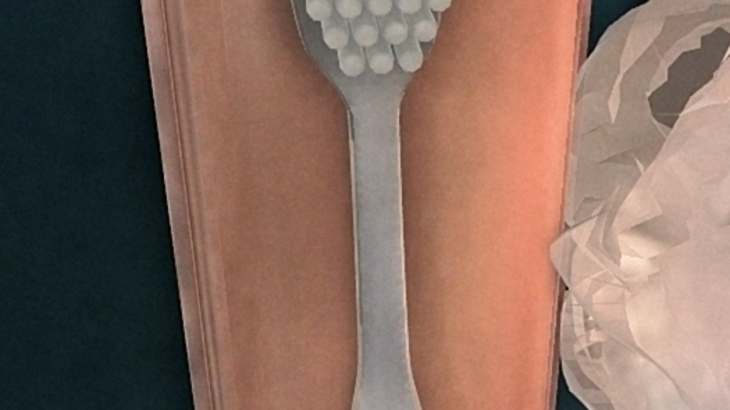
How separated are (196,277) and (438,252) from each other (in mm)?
38

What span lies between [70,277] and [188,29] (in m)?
0.050

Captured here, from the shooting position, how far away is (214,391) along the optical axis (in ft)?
0.534

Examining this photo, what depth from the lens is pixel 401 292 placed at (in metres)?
0.131

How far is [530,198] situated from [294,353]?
33mm

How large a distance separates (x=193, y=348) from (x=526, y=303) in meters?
0.046

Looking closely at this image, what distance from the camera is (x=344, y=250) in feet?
0.439

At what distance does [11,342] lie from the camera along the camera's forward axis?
161mm

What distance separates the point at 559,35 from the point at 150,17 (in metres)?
0.045

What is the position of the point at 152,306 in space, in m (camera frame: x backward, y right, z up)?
(-0.161, -0.029, -0.014)

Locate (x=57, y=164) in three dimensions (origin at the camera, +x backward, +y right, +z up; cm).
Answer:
(-14.9, -3.8, 0.5)

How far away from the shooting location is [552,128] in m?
0.129

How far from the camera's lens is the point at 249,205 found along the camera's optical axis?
129 mm

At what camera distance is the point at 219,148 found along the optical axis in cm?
12.6

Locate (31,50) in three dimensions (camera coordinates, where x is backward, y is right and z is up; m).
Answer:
(-0.141, -0.039, 0.018)

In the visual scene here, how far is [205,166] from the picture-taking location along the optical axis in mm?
128

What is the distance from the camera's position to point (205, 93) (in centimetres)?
12.3
